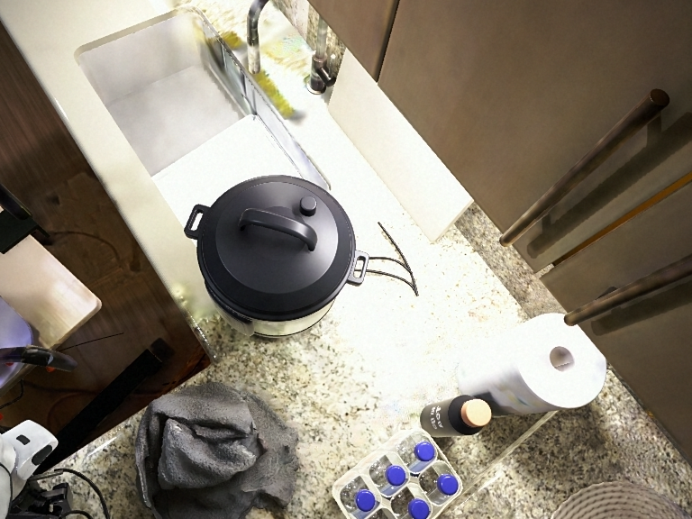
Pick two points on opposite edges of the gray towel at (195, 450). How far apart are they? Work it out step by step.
Real span ≈ 28.5 cm
Edges: (135, 450), (295, 450)
Span in the image = 295 - 135 = 160 px
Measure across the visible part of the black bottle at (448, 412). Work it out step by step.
Real span ≈ 6.4 cm
Edges: (445, 399), (454, 435)
Span in the image = √((454 - 445)² + (435 - 399)²) = 37 px
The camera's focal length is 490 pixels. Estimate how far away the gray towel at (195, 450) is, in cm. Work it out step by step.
Distance from the camera = focal length · real span / span in the image = 490 · 28.5 / 160 = 87.3 cm
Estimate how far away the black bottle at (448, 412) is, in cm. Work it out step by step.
Distance from the camera = focal length · real span / span in the image = 490 · 6.4 / 37 = 84.8 cm
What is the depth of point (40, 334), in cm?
92.8
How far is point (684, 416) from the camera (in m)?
0.427
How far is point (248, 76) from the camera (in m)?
1.264
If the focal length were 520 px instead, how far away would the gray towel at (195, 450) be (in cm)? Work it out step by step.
Distance from the camera = focal length · real span / span in the image = 520 · 28.5 / 160 = 92.6 cm
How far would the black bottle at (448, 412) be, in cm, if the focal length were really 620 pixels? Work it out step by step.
Distance from the camera = focal length · real span / span in the image = 620 · 6.4 / 37 = 107.2 cm
